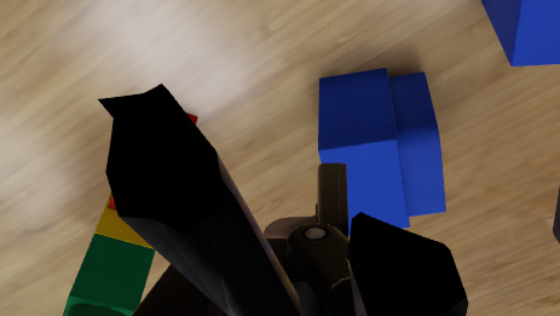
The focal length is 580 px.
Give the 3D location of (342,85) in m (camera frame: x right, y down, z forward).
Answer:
(0.034, -0.039, 0.312)

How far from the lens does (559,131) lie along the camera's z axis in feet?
1.105

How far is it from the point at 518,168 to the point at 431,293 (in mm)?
369

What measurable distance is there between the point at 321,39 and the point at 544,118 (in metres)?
0.144

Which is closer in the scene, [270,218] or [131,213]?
[131,213]

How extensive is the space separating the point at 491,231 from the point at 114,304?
0.838ft

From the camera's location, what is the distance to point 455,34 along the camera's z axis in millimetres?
299

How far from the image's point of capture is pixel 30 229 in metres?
0.422

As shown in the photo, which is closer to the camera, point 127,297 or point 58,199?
point 127,297

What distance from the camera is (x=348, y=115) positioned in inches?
11.43

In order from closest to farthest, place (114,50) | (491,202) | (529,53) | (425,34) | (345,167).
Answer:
(345,167)
(529,53)
(425,34)
(114,50)
(491,202)

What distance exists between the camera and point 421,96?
29.1 centimetres

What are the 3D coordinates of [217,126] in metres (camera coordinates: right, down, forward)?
(-0.037, -0.019, 0.351)

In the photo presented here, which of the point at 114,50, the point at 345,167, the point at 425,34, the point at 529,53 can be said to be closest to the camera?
the point at 345,167

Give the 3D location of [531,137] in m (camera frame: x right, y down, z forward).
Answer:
(0.154, -0.012, 0.341)

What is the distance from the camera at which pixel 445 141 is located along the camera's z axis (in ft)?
1.140

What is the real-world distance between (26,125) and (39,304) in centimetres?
18.5

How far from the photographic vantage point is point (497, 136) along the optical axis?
0.342m

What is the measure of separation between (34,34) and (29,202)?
133 mm

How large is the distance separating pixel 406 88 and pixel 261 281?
0.938 feet

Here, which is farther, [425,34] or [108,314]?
[425,34]

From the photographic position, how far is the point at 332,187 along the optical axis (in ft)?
0.480

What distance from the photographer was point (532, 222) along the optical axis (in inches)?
15.35
